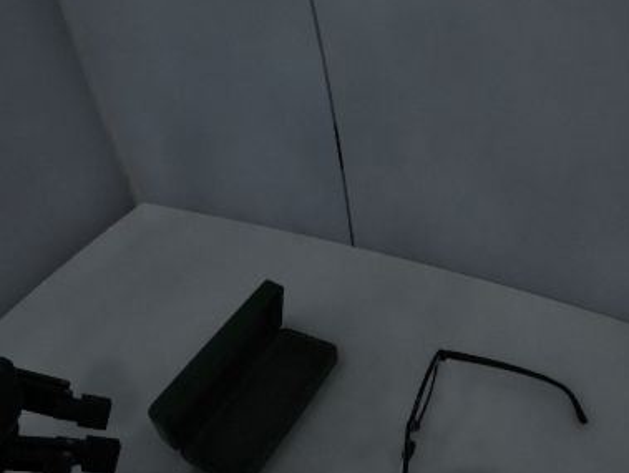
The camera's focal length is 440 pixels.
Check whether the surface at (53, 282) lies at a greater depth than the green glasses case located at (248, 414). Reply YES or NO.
YES

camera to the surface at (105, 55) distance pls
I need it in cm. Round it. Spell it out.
Fifty-eight centimetres

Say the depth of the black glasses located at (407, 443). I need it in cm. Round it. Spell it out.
Twenty-seven centimetres

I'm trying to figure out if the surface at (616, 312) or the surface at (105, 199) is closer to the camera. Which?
The surface at (616, 312)

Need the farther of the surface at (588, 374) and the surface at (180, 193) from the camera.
The surface at (180, 193)

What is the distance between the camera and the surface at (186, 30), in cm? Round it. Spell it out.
Forty-eight centimetres

